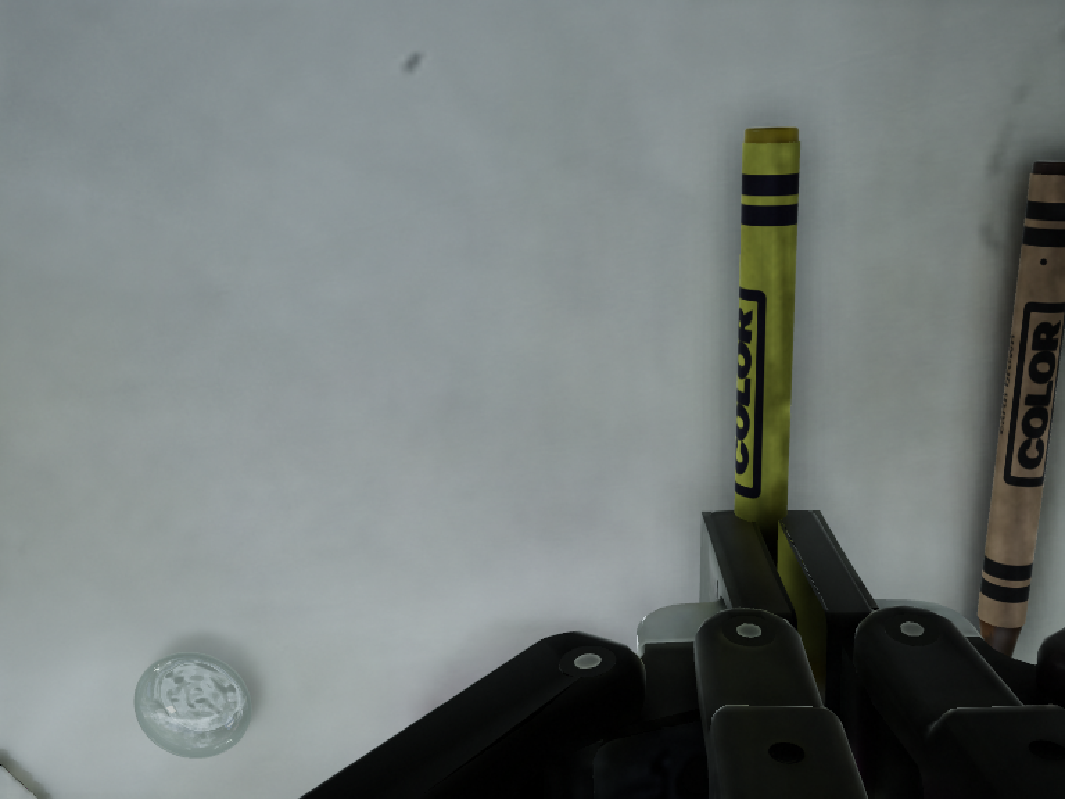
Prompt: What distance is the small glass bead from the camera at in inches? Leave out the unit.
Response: 7.7

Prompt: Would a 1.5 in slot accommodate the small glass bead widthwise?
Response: yes

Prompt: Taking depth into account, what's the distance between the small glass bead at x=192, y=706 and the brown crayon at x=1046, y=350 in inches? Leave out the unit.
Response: 6.2

